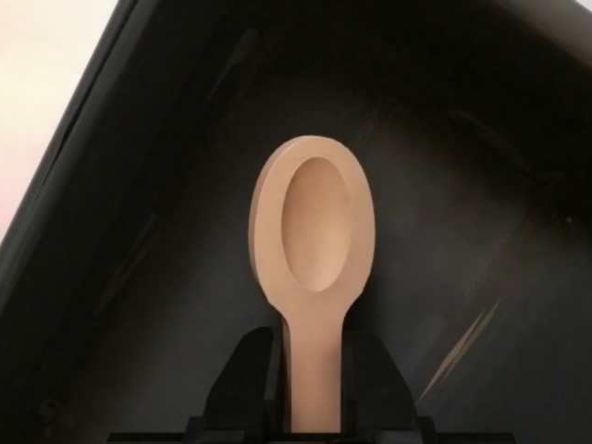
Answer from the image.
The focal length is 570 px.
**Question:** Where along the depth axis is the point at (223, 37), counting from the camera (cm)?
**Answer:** ~18.0 cm.

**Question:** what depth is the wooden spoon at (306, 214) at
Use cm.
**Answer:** ~16.0 cm.

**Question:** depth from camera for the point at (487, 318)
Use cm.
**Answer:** ~20.9 cm.

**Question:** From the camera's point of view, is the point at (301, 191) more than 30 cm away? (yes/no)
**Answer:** No.

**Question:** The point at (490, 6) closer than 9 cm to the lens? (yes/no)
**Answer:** No.

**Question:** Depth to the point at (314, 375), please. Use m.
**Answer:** ~0.164 m.

